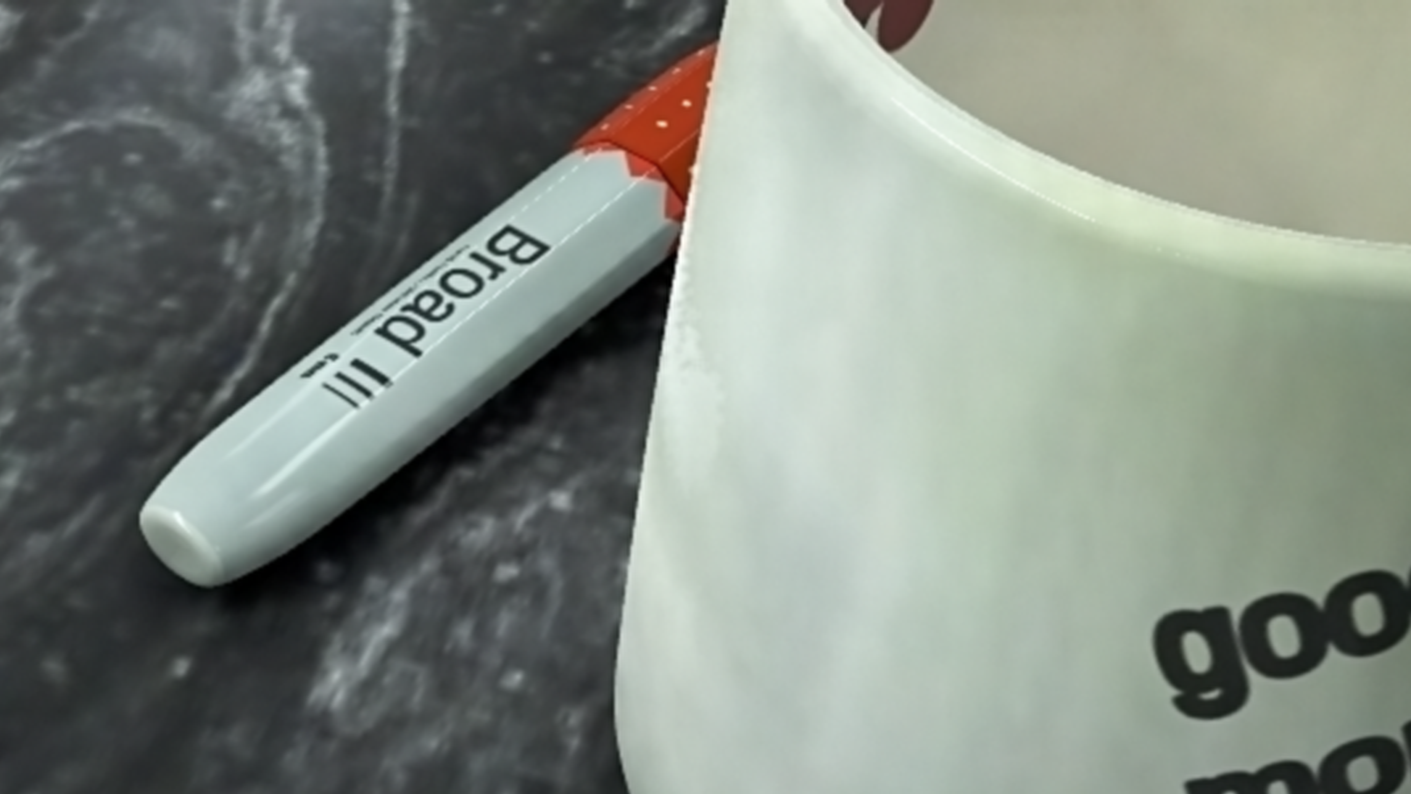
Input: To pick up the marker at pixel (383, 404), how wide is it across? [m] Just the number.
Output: 0.019
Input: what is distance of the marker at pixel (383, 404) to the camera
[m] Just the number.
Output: 0.273
